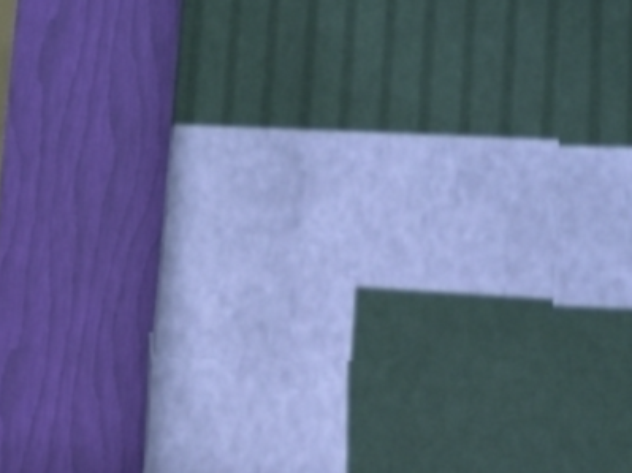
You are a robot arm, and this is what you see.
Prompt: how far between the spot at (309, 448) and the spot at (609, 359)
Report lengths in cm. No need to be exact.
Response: 5

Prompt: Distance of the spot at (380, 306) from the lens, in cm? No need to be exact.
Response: 16

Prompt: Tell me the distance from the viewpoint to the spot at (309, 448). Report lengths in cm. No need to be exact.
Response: 16

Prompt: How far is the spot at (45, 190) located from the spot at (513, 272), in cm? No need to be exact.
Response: 9

